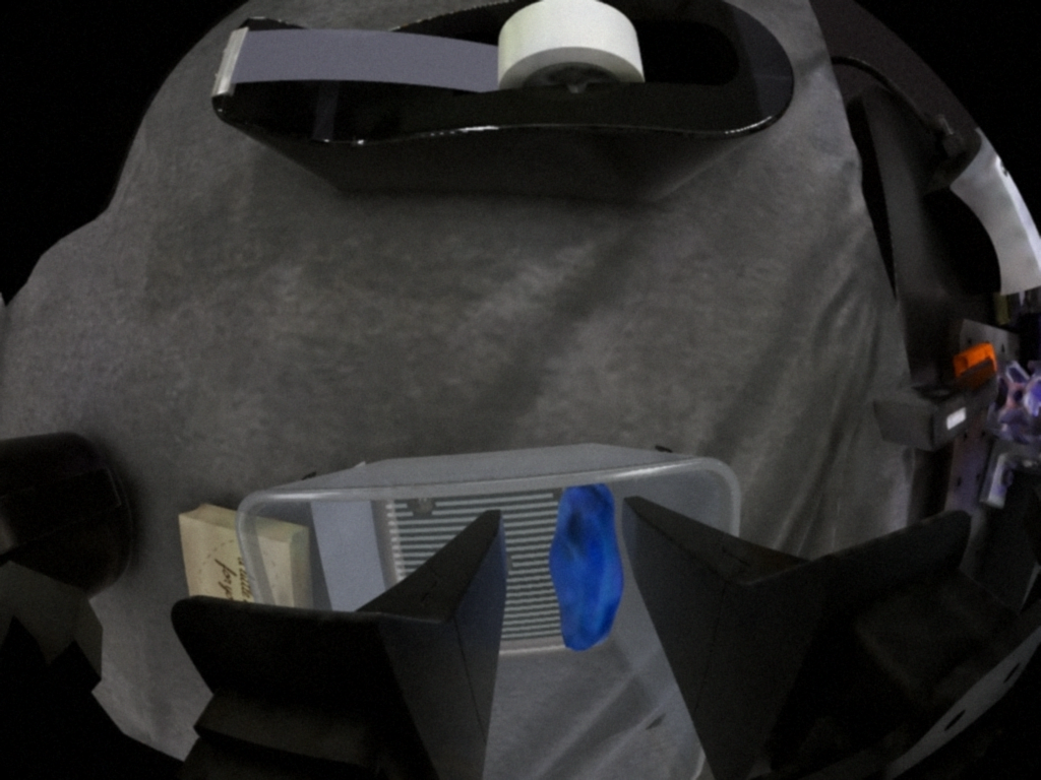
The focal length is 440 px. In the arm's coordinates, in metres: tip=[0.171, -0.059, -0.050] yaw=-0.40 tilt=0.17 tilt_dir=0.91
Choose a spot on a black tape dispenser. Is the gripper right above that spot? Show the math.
Black tape dispenser: at (320, 122)
Going straight down, the gripper lands at: (547, 483)
Offset right in the picture ≈ -0.058 m
Offset up in the picture ≈ 0.116 m
Picture right, in the arm's axes = (cos(yaw), sin(yaw)) = (cos(-0.40), sin(-0.40)) = (0.921, -0.389)
Picture up, in the arm's axes = (-sin(yaw), cos(yaw)) = (0.389, 0.921)
Move = offset right · picture right + offset up · picture up = -0.058 · (0.921, -0.389) + 0.116 · (0.389, 0.921) = (-0.008, 0.129) m
Target = tip + move = (0.171, -0.059) + (-0.008, 0.129) = (0.163, 0.070) m
Length of the move = √((-0.008)² + 0.129²) = 0.129 m
Lined up (within 0.02 m)? 0.129 ≥ 0.02, so no
